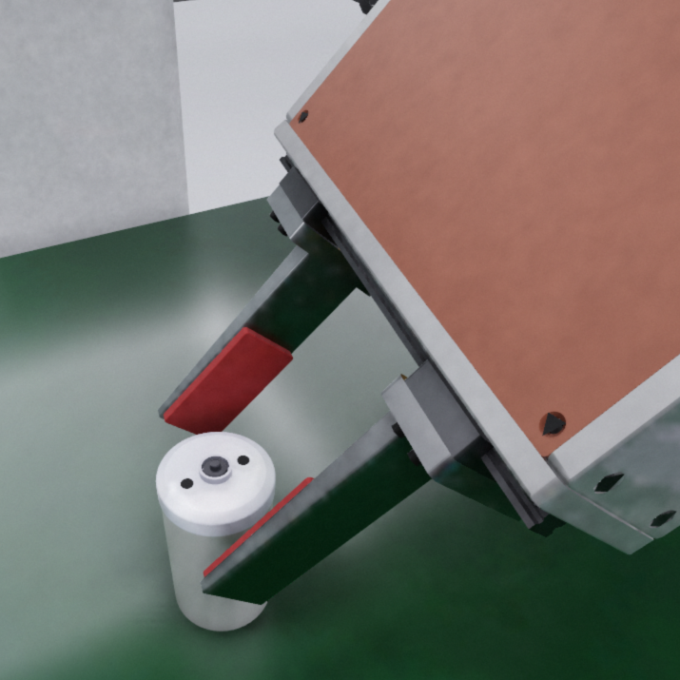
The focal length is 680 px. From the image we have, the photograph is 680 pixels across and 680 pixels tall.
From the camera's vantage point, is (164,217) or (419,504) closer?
(419,504)

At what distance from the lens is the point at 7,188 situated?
41.2 cm

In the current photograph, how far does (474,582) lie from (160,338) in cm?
19.4

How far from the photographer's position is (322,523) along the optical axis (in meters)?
0.165

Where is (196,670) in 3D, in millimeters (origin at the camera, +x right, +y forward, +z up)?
(-48, 214, -110)

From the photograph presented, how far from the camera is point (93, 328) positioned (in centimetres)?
34.6

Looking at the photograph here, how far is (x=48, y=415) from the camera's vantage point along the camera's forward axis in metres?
0.296

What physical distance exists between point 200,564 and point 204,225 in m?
0.278

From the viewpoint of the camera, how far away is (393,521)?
0.269 m

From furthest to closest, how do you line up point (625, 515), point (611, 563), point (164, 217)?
point (164, 217) → point (611, 563) → point (625, 515)

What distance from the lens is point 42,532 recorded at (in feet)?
0.814

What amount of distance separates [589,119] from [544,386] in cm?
5.5

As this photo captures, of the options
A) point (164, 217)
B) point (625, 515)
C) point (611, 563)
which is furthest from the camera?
point (164, 217)

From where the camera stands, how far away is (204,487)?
0.191 m

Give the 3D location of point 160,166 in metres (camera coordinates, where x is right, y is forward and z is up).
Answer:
(-0.120, 0.450, 0.114)

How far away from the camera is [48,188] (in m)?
0.424

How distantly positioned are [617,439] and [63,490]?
0.225 metres

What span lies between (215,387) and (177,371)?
119mm

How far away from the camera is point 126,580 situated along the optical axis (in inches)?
9.29

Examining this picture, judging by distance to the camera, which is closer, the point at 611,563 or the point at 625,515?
the point at 625,515

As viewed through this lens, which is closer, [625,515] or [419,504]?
[625,515]

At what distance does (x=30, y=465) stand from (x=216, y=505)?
12.9 centimetres

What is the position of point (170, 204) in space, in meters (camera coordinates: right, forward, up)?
(-0.119, 0.469, 0.093)
